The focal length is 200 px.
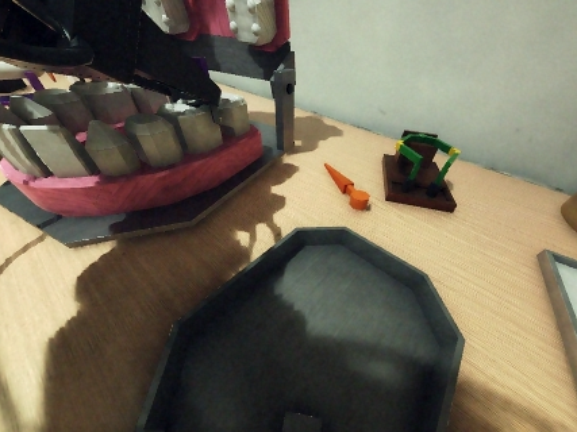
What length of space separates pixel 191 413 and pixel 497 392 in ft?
0.447

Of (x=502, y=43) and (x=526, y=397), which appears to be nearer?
(x=526, y=397)

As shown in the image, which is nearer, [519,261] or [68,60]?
[68,60]

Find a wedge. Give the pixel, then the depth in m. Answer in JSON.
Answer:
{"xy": [360, 201], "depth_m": 0.170}

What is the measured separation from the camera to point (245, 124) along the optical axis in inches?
8.49

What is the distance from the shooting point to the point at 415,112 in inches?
10.50

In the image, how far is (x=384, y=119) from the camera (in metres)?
0.301

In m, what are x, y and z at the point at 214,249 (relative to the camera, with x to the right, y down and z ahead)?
(-0.049, 0.024, 0.152)

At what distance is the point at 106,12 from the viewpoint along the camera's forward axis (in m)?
0.086

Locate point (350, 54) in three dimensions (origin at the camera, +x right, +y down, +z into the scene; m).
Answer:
(0.097, -0.238, 0.292)

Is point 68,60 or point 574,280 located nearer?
point 68,60

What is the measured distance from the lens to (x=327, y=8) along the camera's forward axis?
285 millimetres

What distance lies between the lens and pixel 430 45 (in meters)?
0.224

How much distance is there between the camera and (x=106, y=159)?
15.0 cm

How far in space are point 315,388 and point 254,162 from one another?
7.88 inches

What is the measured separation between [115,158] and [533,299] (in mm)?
290

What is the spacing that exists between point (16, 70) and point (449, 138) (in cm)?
63.9

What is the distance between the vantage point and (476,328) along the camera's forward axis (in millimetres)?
104
